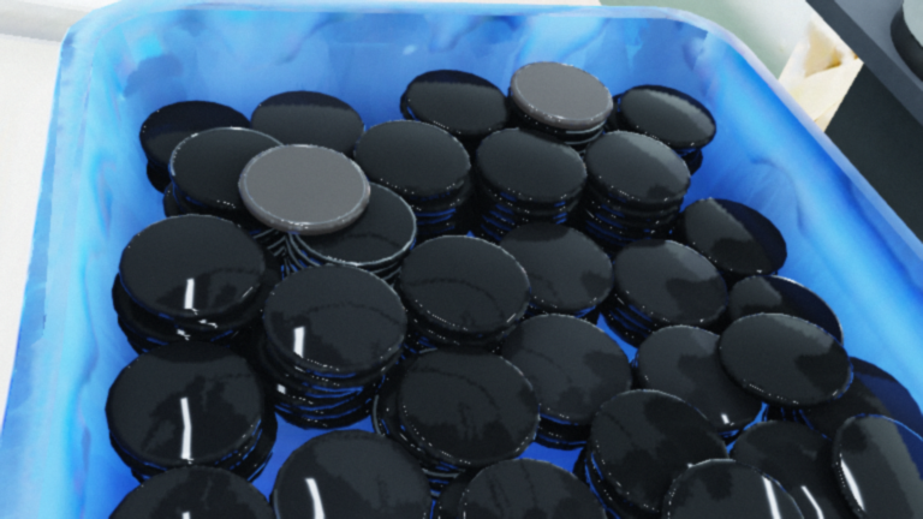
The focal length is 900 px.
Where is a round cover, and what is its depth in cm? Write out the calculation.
Pixel: (291, 185)
Edges: (239, 189), (369, 189)
Size in the image = 369 - 239 = 130 px
Physical size ~ 3.7 cm
Distance = focal length * physical size / size in the image = 900 * 3.7 / 130 = 25.6 cm
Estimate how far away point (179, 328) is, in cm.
22.9
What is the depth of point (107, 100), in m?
0.274
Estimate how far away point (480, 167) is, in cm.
28.6
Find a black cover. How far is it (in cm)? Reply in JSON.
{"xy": [475, 398], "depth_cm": 22.6}
